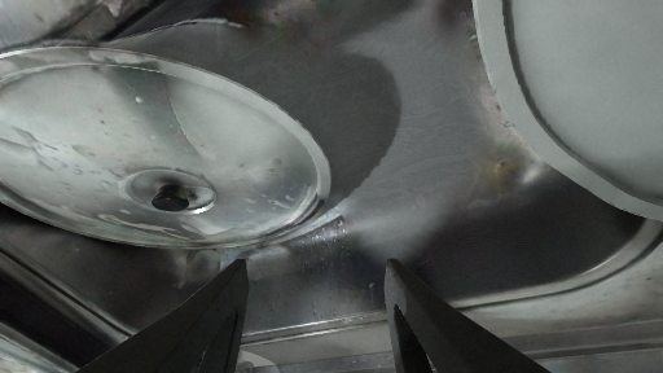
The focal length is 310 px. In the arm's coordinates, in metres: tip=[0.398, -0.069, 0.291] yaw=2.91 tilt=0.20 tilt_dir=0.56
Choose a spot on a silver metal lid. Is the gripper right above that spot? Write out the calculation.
Silver metal lid: pixel (192, 154)
Spot straight below the gripper: (355, 74)
Error right in the picture ~ -0.125 m
Error up in the picture ~ -0.047 m
Picture right, in the arm's axes = (cos(yaw), sin(yaw)) = (cos(2.91), sin(2.91)) = (-0.973, 0.230)
Picture up, in the arm's axes = (-sin(yaw), cos(yaw)) = (-0.230, -0.973)
Move = error right * picture right + error up * picture up = -0.125 * (-0.973, 0.230) + (-0.047) * (-0.230, -0.973) = (0.132, 0.017) m
Target = tip + move = (0.398, -0.069) + (0.132, 0.017) = (0.530, -0.052) m
Length of the move = sqrt(0.132**2 + 0.017**2) = 0.133 m
Lined up (within 0.02 m)? 0.133 >= 0.02, so no
